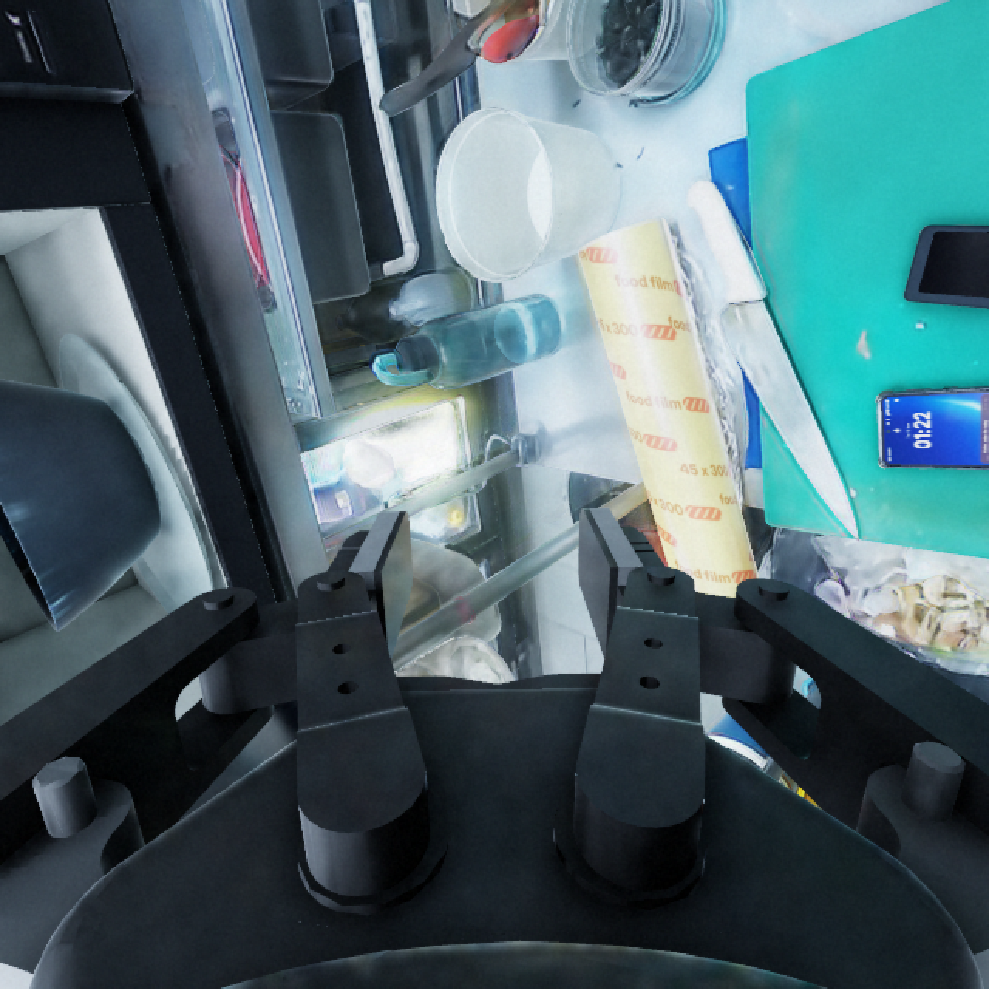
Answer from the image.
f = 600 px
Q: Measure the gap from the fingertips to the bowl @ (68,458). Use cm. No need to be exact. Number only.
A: 31
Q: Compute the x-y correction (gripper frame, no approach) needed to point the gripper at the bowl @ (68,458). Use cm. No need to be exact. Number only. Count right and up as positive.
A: [-24, -3]
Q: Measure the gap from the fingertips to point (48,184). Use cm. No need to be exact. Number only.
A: 29
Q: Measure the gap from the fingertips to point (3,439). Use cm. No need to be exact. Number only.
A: 31
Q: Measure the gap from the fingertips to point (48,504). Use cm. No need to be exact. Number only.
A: 30
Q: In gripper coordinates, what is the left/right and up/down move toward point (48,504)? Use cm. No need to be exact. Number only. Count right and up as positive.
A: [-24, -5]
